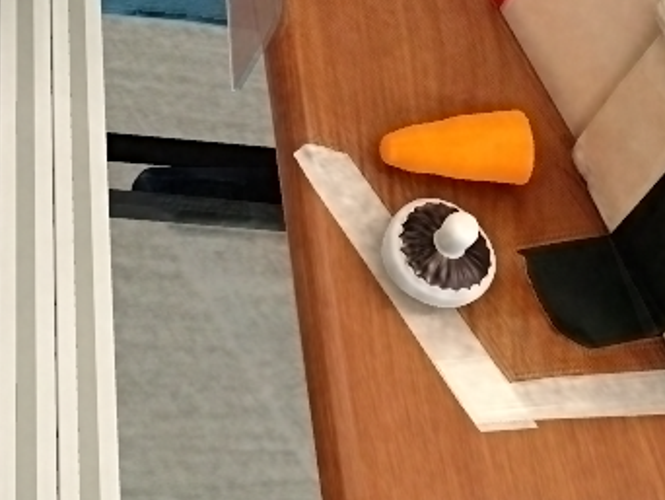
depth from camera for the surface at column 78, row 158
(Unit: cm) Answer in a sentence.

The surface at column 78, row 158 is at a depth of 50.6cm.

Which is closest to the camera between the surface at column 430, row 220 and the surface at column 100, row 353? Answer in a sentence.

Looking at the surface at column 430, row 220 and the surface at column 100, row 353, the camera sits closer to the surface at column 100, row 353.

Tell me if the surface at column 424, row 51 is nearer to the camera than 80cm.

yes

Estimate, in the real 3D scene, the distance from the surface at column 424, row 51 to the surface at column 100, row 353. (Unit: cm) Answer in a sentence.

Between the surface at column 424, row 51 and the surface at column 100, row 353, the distance is 23.5cm.

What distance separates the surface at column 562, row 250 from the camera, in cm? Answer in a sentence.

The surface at column 562, row 250 appears at a camera distance of 59.6cm.

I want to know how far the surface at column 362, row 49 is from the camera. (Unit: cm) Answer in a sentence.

Looking through the camera, the surface at column 362, row 49 is about 61.8cm away.

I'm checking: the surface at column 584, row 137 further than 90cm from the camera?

no

